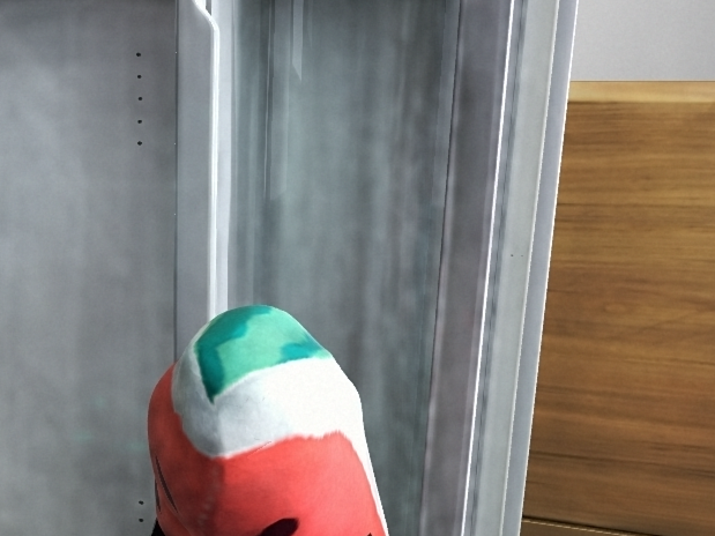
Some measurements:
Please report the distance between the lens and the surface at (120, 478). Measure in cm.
33.5 cm
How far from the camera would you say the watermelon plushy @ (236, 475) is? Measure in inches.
3.2 in
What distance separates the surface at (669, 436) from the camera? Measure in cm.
47.4 cm
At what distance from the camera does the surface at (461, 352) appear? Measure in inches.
8.2 in
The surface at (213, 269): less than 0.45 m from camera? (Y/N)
Y
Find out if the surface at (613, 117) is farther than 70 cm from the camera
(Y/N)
N
